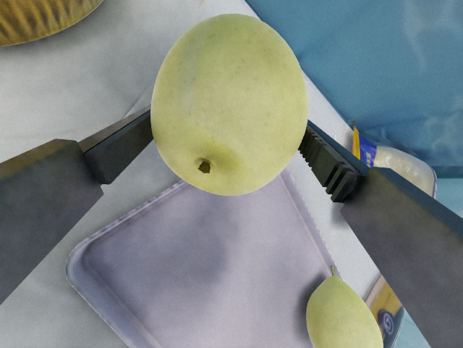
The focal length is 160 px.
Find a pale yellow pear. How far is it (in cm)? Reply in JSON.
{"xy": [254, 92], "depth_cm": 4.9}
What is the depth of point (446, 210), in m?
0.034
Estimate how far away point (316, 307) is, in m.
0.189
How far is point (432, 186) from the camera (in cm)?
28.2
